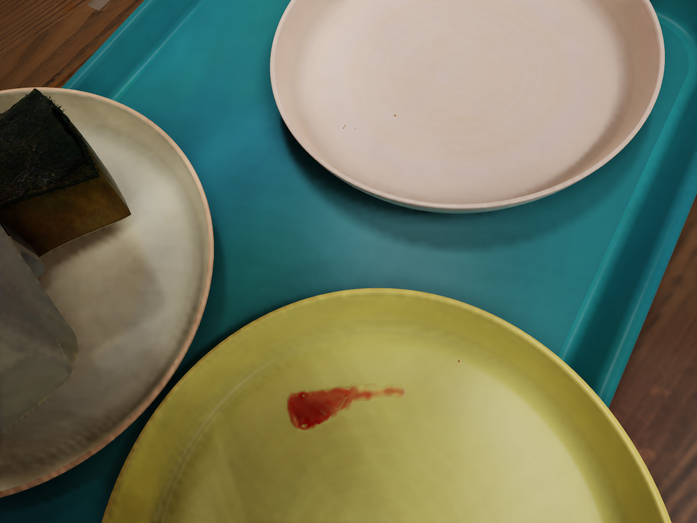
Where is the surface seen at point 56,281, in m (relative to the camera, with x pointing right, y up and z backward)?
(-0.133, -0.009, -0.242)

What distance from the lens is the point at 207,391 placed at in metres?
0.214

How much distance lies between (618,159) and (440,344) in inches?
4.91

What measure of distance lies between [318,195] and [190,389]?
0.347ft

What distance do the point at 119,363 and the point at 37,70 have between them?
204 millimetres

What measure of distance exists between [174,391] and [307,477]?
0.060 meters

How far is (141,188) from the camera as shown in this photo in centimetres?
25.8

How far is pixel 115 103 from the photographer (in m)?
0.252

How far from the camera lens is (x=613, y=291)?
213 millimetres

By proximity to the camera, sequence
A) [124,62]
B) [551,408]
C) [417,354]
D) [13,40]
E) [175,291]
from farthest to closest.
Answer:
[13,40] > [124,62] > [175,291] > [417,354] > [551,408]

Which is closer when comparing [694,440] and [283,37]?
[694,440]

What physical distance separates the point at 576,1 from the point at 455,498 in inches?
10.06

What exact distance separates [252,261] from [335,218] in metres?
0.043

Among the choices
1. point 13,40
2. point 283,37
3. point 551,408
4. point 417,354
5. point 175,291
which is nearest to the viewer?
point 551,408

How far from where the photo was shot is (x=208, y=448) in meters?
0.211

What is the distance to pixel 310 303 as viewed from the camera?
0.209m

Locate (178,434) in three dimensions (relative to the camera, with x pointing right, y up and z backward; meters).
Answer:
(-0.067, -0.068, -0.209)

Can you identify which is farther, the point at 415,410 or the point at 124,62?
the point at 124,62

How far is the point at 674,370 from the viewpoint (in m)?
0.208

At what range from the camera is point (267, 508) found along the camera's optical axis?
195 mm

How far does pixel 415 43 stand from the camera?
0.283 metres

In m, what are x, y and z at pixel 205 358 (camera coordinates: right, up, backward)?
(-0.056, -0.038, -0.208)

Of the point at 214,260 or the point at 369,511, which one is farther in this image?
the point at 214,260
